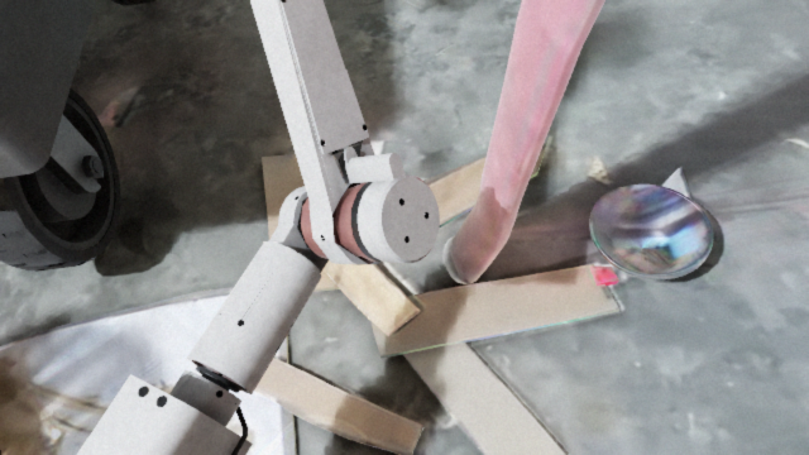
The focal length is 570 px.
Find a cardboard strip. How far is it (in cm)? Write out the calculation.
Location: (449, 382)
Edge pixels: (460, 425), (505, 386)
Span in pixels = √((505 − 460)² + (425 − 386)²) = 60 px
Physical span ≈ 4.7 cm
Distance from the camera = focal length × physical span / span in pixels = 570 × 4.7 / 60 = 44.6 cm
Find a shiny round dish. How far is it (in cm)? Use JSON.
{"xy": [626, 228], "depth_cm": 51.5}
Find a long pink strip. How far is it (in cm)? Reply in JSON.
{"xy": [527, 94], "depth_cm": 28.0}
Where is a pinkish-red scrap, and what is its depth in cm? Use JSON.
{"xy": [599, 274], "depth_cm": 49.0}
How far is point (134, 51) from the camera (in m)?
0.730
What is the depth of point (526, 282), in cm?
49.5
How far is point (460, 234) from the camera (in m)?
0.488
